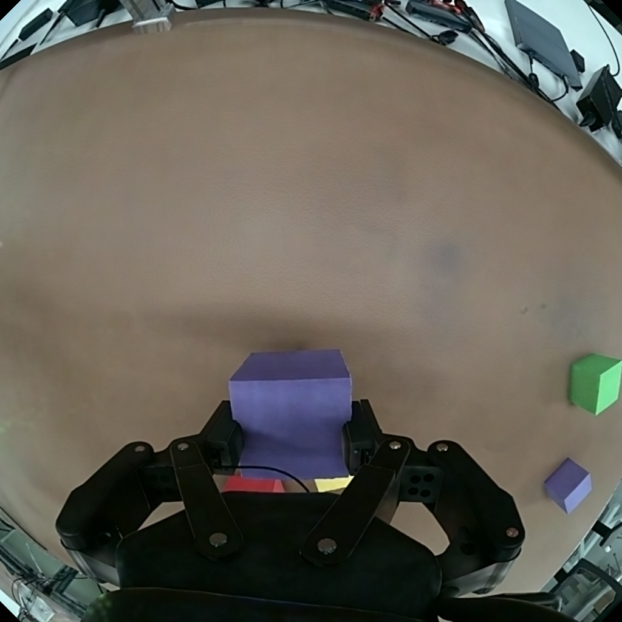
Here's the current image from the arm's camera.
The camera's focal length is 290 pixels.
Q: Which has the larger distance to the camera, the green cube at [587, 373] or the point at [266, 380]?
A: green cube at [587, 373]
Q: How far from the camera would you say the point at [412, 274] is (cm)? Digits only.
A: 28.1
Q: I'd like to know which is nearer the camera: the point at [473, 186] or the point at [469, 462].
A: point at [469, 462]
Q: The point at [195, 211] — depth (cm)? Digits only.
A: 27.3
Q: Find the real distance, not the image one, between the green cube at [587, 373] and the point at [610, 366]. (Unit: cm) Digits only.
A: 3.8
